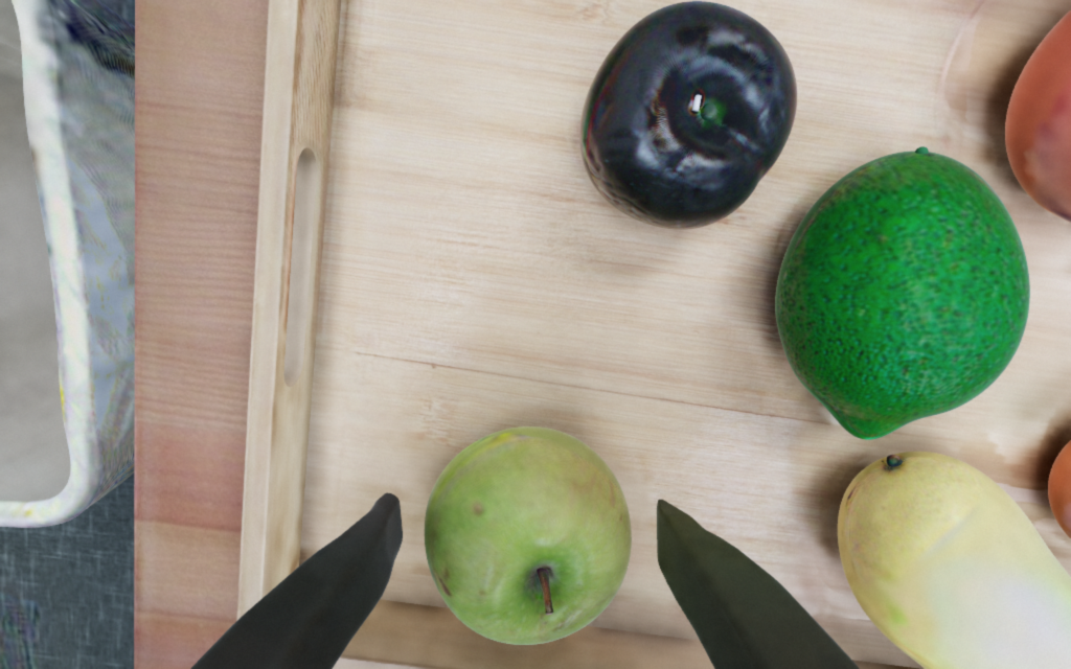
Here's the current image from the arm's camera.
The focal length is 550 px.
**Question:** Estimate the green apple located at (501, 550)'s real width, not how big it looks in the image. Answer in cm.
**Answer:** roughly 6.5 cm

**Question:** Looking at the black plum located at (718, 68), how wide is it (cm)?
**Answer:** 5.5 cm, roughly.

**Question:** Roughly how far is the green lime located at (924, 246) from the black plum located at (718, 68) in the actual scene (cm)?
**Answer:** Roughly 7.3 cm in a straight line.

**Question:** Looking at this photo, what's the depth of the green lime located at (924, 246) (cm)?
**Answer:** Approximately 14.6 cm.

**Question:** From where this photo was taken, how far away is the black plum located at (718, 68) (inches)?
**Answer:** 5.4 in, roughly.

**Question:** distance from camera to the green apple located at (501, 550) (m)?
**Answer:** I'd estimate 0.157 m.

